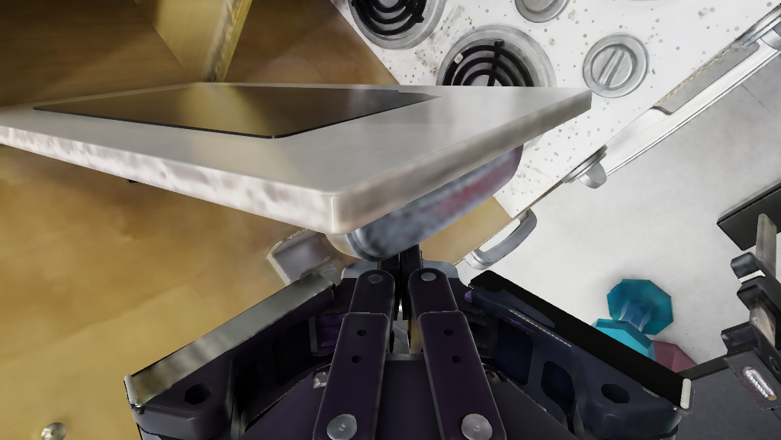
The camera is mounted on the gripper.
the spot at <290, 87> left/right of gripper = left
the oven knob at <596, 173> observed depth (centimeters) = 50.5
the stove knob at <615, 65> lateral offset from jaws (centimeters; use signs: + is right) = +18.6
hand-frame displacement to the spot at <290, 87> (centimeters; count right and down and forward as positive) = (-6.3, -3.7, +12.3)
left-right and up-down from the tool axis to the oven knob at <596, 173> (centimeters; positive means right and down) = (+21.7, +9.1)
